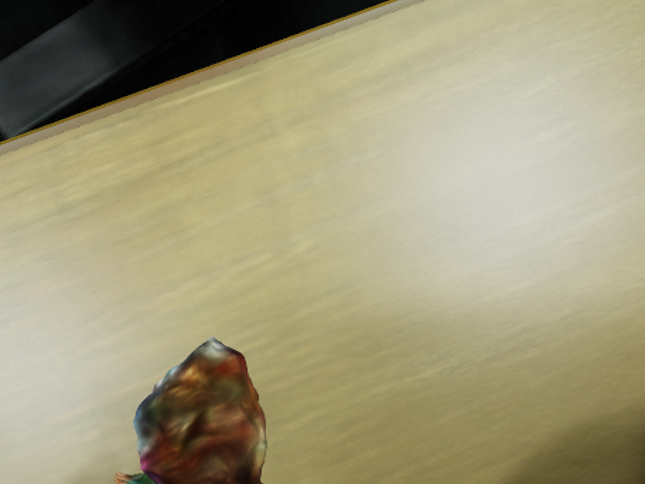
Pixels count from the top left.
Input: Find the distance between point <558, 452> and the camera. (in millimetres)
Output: About 214 mm from the camera.
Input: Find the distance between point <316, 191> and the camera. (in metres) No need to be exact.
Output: Roughly 0.22 m from the viewpoint.
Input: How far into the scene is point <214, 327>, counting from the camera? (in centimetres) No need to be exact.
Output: The camera is 21 cm from point <214, 327>.
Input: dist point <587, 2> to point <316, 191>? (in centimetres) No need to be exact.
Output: Somewhere around 7 cm.
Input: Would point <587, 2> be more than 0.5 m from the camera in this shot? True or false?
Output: False
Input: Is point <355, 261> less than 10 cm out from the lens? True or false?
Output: False
